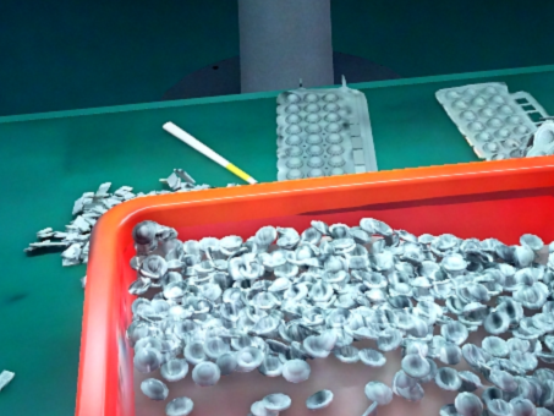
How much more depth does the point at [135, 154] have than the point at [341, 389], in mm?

441

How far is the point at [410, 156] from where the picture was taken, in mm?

1129

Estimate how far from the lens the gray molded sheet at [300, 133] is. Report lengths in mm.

1172

